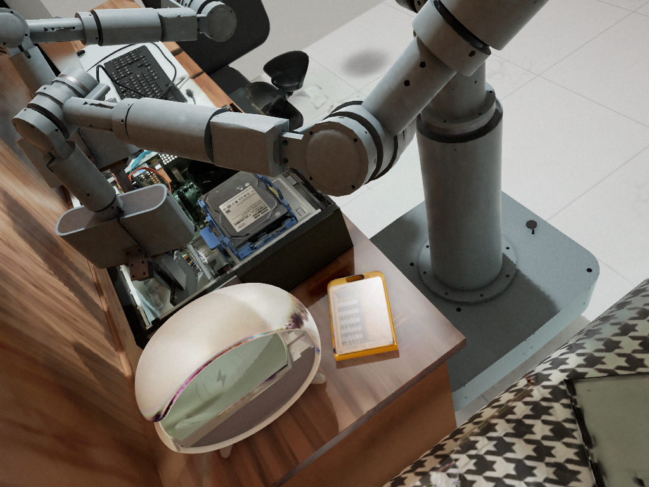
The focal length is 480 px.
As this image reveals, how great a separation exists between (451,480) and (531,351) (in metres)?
0.639

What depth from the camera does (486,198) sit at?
989 mm

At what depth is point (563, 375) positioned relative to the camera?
29.12 inches

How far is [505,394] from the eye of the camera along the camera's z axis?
76.5 cm

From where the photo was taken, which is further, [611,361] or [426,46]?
[611,361]

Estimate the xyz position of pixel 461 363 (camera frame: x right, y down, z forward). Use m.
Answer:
(0.324, 0.283, 1.138)

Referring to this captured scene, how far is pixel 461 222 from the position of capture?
3.394 ft

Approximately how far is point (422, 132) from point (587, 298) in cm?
66.5

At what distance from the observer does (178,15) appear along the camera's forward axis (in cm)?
80.8

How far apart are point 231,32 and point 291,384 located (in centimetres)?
65.2

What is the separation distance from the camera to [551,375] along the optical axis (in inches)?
29.47

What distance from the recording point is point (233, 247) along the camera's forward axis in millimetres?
745

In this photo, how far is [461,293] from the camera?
1233 mm

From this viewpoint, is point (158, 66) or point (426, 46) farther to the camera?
point (158, 66)

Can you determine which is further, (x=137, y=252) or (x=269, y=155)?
(x=137, y=252)

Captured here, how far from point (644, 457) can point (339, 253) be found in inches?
20.31

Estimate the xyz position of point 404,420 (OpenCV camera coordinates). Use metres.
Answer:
(0.131, 0.291, 0.793)
